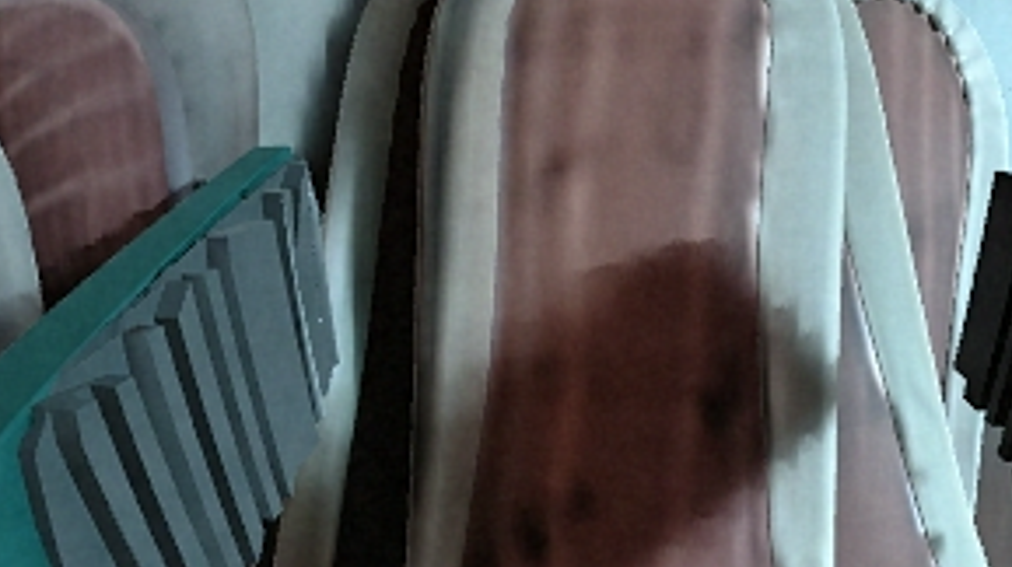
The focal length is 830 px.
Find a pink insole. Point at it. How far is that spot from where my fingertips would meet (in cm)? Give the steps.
Where the fingertips would meet: at (659, 264), depth ~ 8.0 cm
Pink insole: at (674, 414), depth ~ 9.5 cm
Forward = object depth - fingertip depth = 9.5 - 8.0 = 1.5 cm
Right of the fingertips ~ 0.3 cm
Down from the fingertips ~ 1.7 cm
Distance = sqrt(forward**2 + right**2 + down**2) = sqrt(1.5**2 + 0.3**2 + 1.7**2) = 2.3 cm
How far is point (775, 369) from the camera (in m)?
0.096
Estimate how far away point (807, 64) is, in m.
0.101
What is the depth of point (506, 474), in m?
0.095
